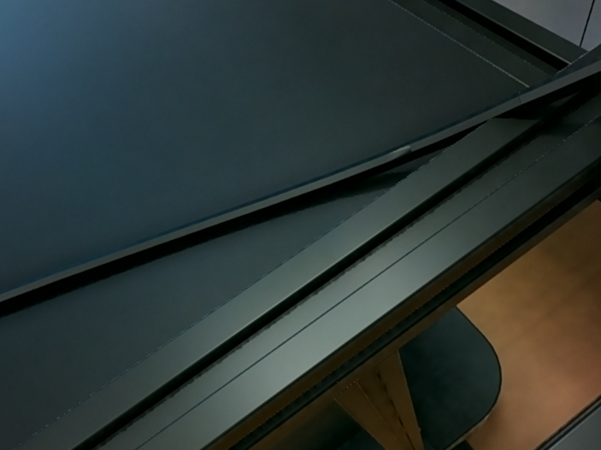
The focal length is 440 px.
Depth reading at the point at [253, 289], in centimeters? Roughly is fine. Leave out the unit.
12
Depth reading at the point at [348, 149], in centimeters? Roughly is fine. Leave out the unit.
17
Depth reading at the point at [511, 404], in centimeters? Roughly is fine. Leave out the unit.
75
